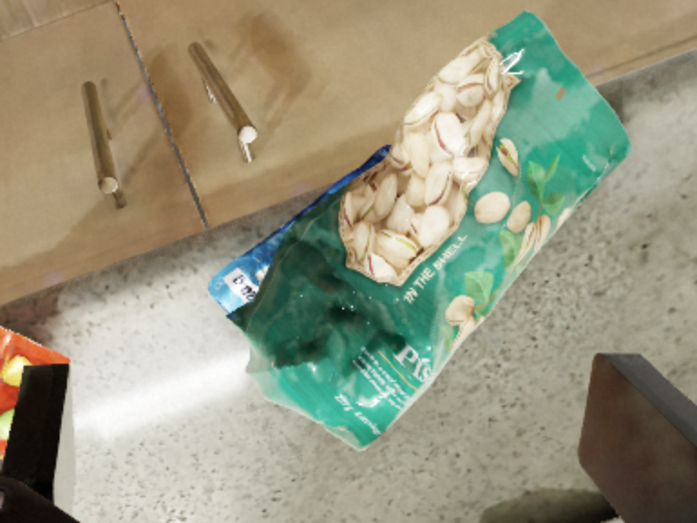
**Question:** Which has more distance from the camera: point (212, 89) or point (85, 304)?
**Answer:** Point (212, 89).

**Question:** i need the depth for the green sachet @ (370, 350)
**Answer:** About 16.4 inches.

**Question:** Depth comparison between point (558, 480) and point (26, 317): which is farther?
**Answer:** Point (558, 480).

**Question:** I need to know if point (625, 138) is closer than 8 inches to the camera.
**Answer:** No.

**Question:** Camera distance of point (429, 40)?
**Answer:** About 27.9 inches.

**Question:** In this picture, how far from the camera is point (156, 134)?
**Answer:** About 27.2 inches.

